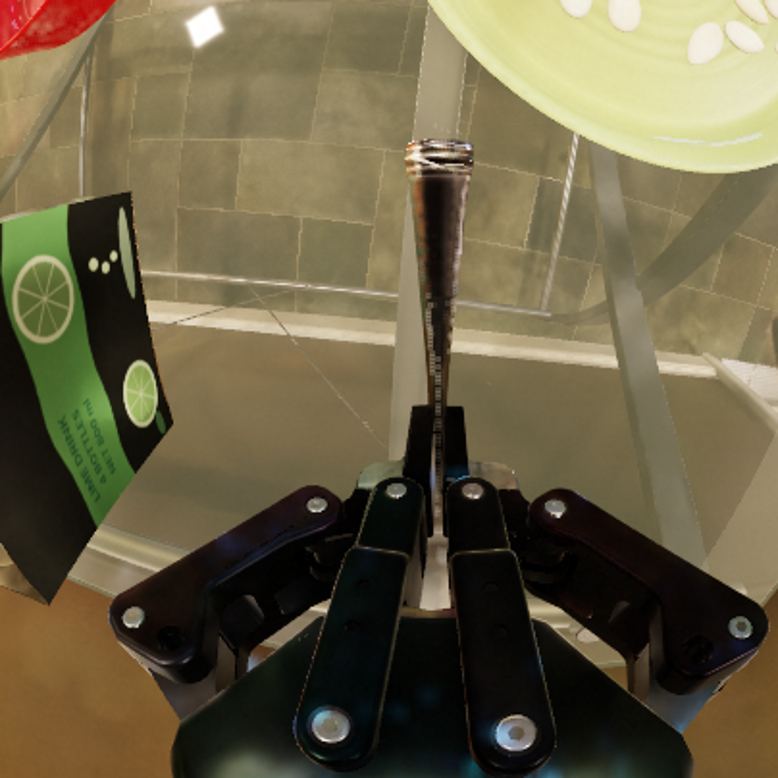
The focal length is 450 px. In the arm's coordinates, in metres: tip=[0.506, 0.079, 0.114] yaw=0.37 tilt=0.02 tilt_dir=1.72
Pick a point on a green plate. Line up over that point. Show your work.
Green plate: at (649, 116)
Spot straight below the gripper: (440, 379)
Error right in the picture ≈ 0.074 m
Error up in the picture ≈ 0.102 m
Picture right, in the arm's axes = (cos(yaw), sin(yaw)) = (cos(0.37), sin(0.37)) = (0.932, 0.362)
Picture up, in the arm's axes = (-sin(yaw), cos(yaw)) = (-0.362, 0.932)
Move = error right × picture right + error up × picture up = 0.074 × (0.932, 0.362) + 0.102 × (-0.362, 0.932) = (0.032, 0.122) m
New position = tip + move = (0.506, 0.079) + (0.032, 0.122) = (0.538, 0.201) m
Length of the move = √(0.032² + 0.122²) = 0.126 m
Lined up before moving (within 0.02 m)? 0.126 ≥ 0.02, so no
